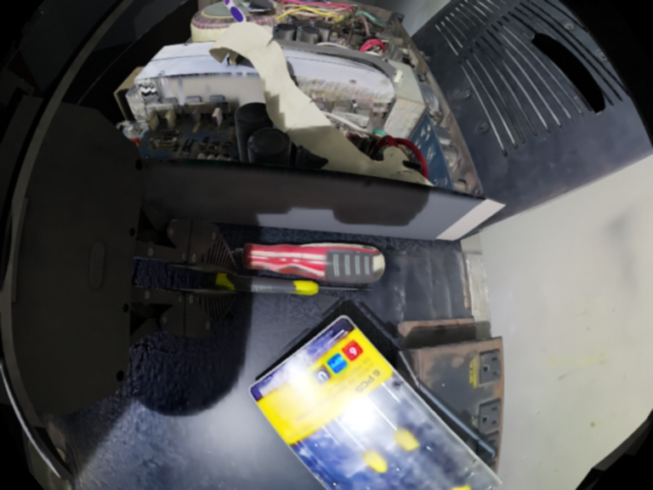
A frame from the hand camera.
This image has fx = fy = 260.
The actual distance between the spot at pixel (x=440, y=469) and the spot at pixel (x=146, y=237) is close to 22.9 cm.
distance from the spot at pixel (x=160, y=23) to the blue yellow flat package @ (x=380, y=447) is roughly 55.2 cm
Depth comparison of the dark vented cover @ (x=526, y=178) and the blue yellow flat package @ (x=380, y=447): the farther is the dark vented cover.
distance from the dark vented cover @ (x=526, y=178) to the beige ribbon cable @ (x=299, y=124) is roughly 21.1 cm
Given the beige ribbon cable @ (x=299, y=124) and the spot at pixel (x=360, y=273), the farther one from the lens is the spot at pixel (x=360, y=273).
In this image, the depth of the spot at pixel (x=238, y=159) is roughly 21.2 cm.
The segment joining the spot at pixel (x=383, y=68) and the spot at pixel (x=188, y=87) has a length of 19.1 cm.
